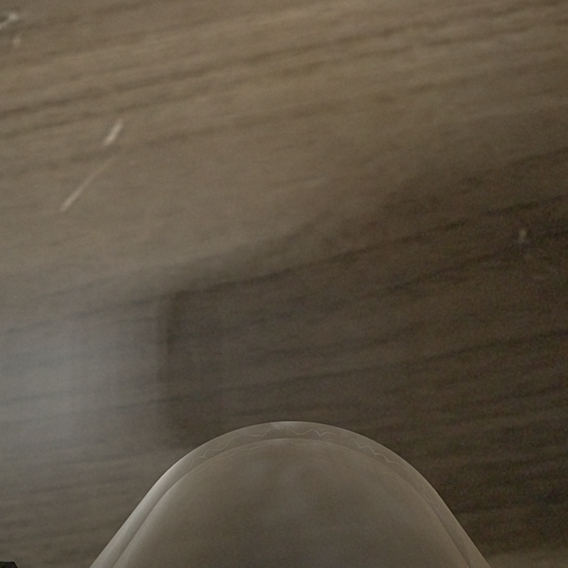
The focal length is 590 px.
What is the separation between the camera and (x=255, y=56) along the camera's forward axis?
0.428 ft

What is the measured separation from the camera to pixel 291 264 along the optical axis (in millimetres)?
131

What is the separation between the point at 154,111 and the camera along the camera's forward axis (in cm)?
13.2

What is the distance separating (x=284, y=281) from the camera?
0.432ft

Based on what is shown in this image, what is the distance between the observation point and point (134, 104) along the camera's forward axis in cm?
13.2

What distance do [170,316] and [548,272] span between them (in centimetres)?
8.5

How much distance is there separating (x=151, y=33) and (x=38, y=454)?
0.10 meters

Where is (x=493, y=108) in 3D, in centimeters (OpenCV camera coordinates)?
(4.6, -3.9, 12.9)

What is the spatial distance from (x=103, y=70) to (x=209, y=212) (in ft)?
0.13

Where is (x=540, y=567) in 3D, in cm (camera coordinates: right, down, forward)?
(5.7, 6.3, 13.1)

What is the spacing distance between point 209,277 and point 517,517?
88 millimetres

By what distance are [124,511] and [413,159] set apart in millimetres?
103

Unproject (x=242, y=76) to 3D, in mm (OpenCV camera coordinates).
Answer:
(-9, -46, 131)

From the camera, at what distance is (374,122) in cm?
13.0

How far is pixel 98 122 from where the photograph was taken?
132mm

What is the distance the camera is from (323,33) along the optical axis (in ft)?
0.43

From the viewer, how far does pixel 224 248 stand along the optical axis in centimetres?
13.2
